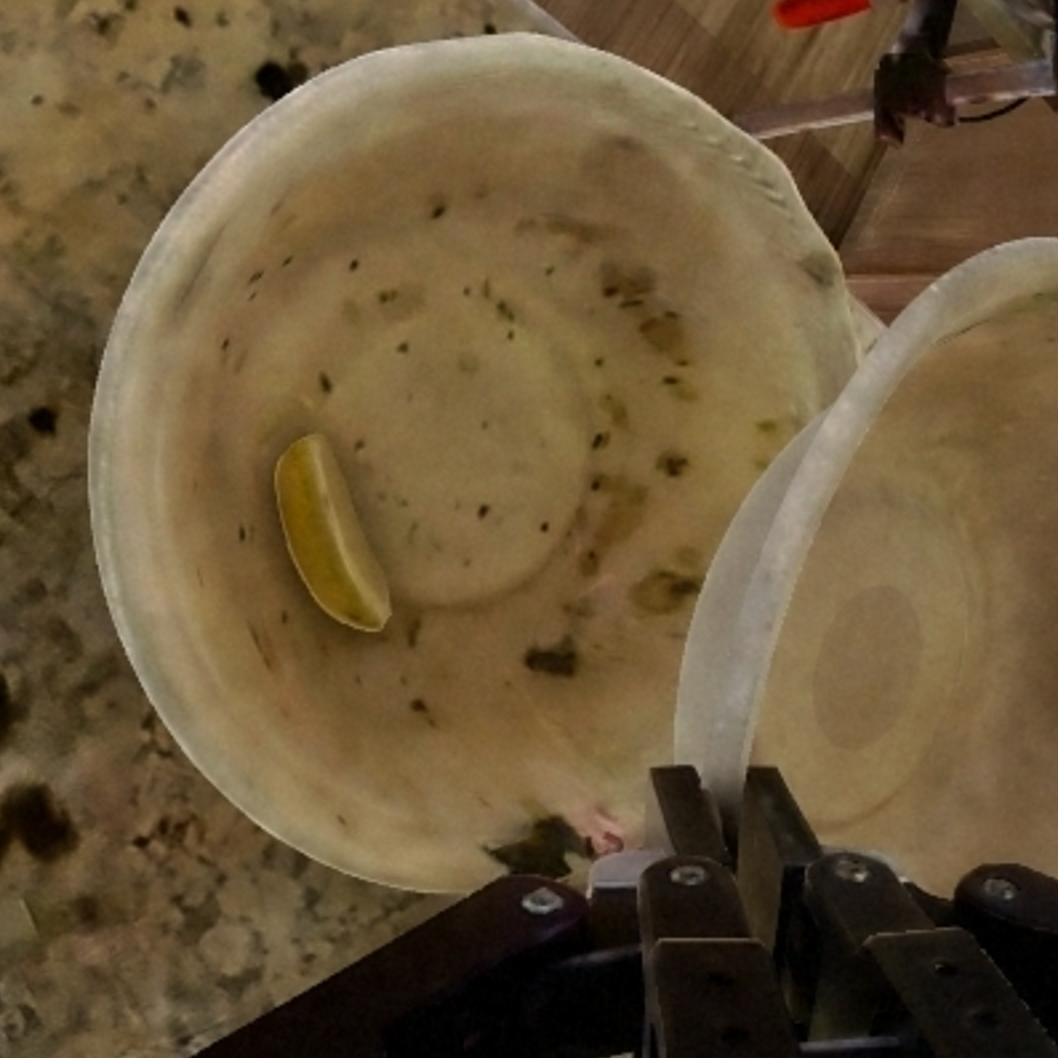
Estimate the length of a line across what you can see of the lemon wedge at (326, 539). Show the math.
True span ≈ 5.2 cm
Opposite edges: (288, 448), (365, 630)
Span in the image = √((365 - 288)² + (630 - 448)²) = 198 px
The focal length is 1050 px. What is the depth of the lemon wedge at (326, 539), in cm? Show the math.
Distance = focal length × true span / span in the image = 1050 × 5.2 / 198 = 27.6 cm
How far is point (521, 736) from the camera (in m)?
0.292
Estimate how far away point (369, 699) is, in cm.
28.0
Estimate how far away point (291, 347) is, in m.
0.253
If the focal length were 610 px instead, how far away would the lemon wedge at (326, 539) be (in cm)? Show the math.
Distance = focal length × true span / span in the image = 610 × 5.2 / 198 = 16.0 cm
